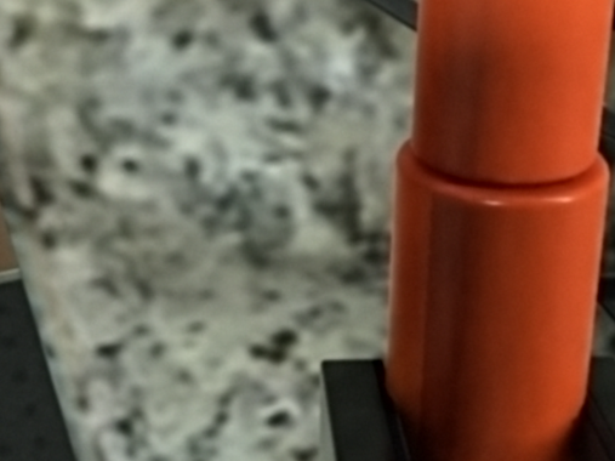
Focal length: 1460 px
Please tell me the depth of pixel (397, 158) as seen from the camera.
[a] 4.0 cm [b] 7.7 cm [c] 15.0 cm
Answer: [c]
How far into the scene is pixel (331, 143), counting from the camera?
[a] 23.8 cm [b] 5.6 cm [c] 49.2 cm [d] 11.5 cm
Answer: [a]
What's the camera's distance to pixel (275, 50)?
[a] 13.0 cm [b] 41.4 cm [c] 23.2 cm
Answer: [c]
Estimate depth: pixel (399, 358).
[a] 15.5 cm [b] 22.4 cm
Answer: [a]
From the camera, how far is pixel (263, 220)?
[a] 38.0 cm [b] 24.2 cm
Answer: [b]
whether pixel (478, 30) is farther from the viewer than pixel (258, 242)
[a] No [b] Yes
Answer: [a]
